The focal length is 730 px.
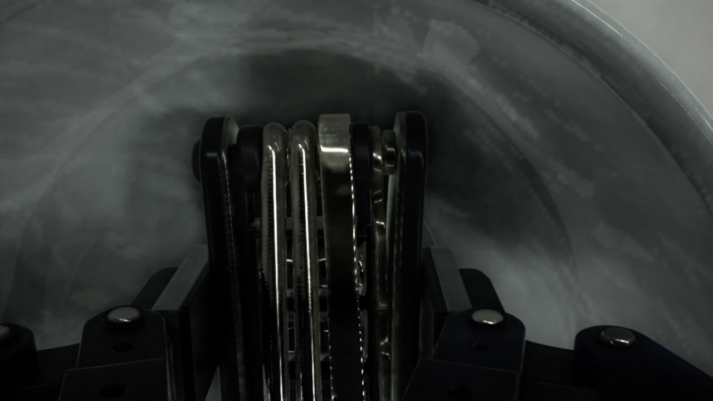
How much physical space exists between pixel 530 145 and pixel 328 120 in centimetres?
4.0

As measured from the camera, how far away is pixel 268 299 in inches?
5.37

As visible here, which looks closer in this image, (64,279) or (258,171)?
(258,171)

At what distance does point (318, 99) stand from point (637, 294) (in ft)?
0.243

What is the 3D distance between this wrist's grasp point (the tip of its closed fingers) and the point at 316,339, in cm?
2.6

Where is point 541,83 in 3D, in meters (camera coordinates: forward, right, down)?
(0.117, 0.030, -0.019)

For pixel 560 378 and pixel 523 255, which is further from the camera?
pixel 523 255

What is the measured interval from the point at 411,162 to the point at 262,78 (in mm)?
37

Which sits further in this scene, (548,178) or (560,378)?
(548,178)

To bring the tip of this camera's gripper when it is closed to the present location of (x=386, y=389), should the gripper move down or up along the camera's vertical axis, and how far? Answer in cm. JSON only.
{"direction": "down", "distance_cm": 2.0}

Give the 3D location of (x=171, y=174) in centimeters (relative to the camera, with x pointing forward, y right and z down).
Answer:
(16.2, -4.1, -0.6)

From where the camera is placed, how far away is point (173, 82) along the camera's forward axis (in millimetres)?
146

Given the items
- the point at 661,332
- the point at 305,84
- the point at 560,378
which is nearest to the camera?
the point at 560,378

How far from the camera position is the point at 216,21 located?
5.03 inches

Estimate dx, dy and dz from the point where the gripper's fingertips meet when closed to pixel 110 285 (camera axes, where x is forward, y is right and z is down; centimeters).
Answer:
(0.6, -4.8, 0.0)

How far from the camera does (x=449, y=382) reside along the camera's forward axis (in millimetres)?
86

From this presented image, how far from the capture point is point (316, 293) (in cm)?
13.7

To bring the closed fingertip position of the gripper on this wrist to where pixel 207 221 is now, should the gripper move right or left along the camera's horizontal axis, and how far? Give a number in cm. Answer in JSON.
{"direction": "left", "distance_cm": 2.0}

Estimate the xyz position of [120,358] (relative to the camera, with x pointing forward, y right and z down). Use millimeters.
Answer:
(102, -33, 22)

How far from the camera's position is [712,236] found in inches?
3.95

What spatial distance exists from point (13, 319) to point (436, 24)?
0.348 feet

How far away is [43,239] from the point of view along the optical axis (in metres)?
0.154

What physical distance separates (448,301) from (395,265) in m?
0.018

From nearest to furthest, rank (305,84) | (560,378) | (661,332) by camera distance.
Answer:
(560,378), (661,332), (305,84)

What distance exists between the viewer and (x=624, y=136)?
107mm

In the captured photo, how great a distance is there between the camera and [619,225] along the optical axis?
0.430 ft

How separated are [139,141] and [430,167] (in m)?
0.063
